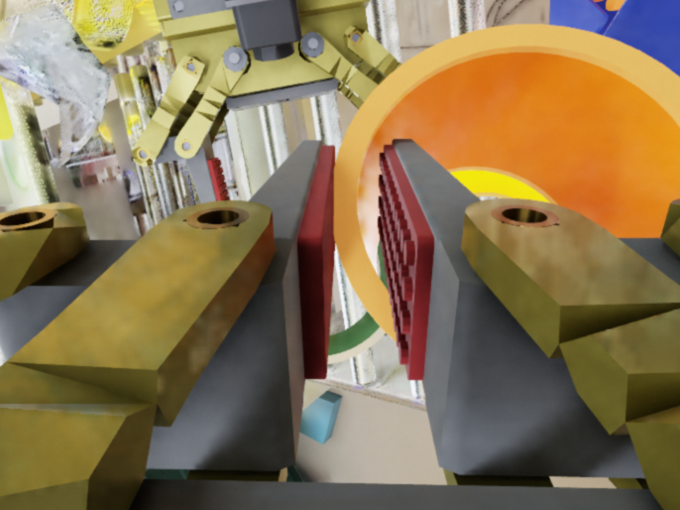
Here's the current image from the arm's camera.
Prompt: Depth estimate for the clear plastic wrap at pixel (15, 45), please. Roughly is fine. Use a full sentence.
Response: The scene depth at the clear plastic wrap at pixel (15, 45) is 34cm.

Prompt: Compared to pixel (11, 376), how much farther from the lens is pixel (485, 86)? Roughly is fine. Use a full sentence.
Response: From the viewpoint, pixel (485, 86) is farther than pixel (11, 376) by approximately 9cm.

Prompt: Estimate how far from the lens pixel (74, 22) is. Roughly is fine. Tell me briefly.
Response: Pixel (74, 22) lies at roughly 39cm from the camera.

